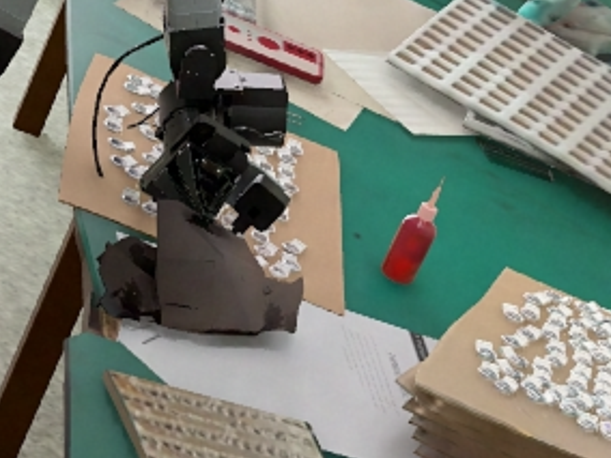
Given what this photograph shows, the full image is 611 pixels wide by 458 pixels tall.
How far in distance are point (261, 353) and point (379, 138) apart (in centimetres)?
68.9

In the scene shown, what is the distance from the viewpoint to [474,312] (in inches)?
100.14

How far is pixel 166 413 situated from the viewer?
7.450ft

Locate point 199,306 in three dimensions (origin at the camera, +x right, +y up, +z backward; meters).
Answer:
(-0.100, -0.073, -2.431)

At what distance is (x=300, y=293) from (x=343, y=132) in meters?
0.602

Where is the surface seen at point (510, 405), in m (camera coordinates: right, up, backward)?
(0.187, -0.161, -2.353)

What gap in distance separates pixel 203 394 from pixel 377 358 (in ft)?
0.920

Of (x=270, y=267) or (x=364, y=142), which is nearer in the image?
(x=270, y=267)

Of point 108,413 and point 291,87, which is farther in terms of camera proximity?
point 291,87

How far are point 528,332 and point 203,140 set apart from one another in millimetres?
370

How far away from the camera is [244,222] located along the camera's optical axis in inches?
102.02

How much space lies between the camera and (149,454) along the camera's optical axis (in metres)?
2.196

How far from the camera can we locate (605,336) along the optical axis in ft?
8.548

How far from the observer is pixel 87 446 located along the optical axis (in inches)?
86.28

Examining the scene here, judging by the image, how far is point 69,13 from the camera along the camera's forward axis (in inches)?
119.36

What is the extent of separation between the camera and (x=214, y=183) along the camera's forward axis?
2.538m

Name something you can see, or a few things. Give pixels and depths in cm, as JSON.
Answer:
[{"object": "cardboard sheet", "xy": [517, 416], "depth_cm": 233.3}, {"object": "dark brown cloth", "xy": [196, 295], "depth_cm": 243.0}, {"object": "small white silver components", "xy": [577, 340], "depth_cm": 256.5}]

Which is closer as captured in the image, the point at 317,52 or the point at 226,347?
the point at 226,347
